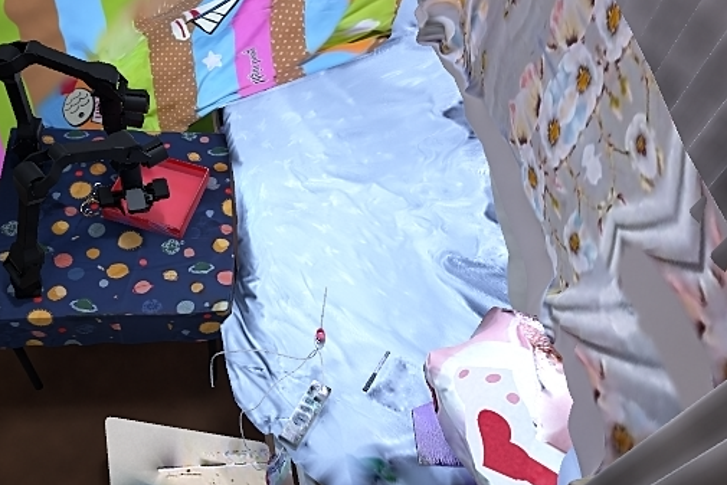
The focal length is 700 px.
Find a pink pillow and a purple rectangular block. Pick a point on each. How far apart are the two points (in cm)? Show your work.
Pink pillow: pixel (498, 379), depth ≈ 162.0 cm
Purple rectangular block: pixel (435, 452), depth ≈ 166.6 cm
Gap in the image plane ≈ 22.9 cm
Depth gap = 166.6 − 162.0 = 4.6 cm
Distance = √(gap in the image plane² + depth gap²) = √(22.9² + 4.6²) = 23.4 cm
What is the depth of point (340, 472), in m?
1.640
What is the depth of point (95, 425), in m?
2.208
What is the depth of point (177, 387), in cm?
230.2
